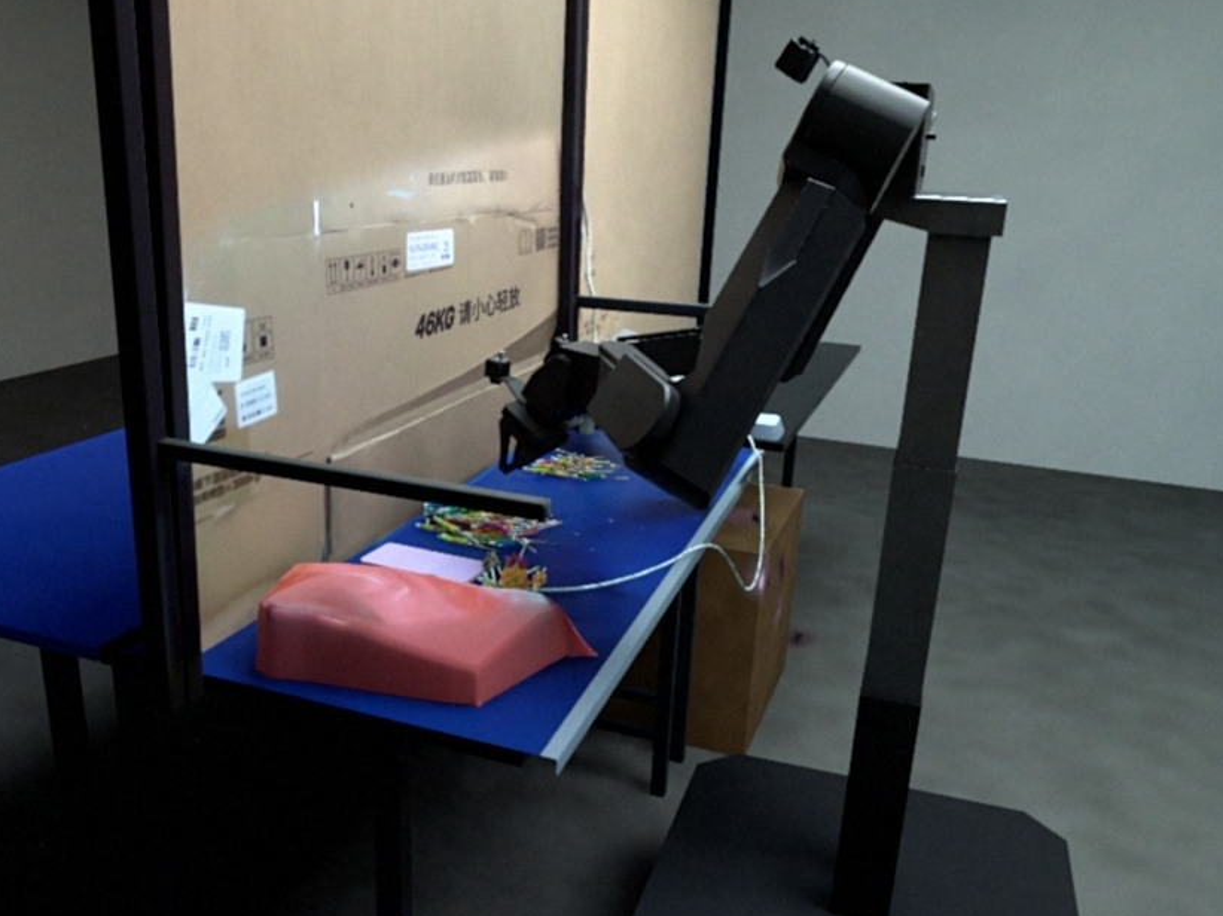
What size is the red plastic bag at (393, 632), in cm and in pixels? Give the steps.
Actual size ≈ 31.9 cm
Edges: (257, 613), (562, 657)
Size in the image = √((562 − 257)² + (657 − 613)²) = 308 px
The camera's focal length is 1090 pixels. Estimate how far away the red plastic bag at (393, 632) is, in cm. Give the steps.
Depth = focal length × actual size ÷ size in the image = 1090 × 31.9 ÷ 308 = 112.9 cm
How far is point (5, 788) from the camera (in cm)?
216.9
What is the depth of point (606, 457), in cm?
191.6
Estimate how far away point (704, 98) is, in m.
2.967
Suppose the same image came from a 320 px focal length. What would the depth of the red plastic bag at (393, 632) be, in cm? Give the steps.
Depth = focal length × actual size ÷ size in the image = 320 × 31.9 ÷ 308 = 33.1 cm
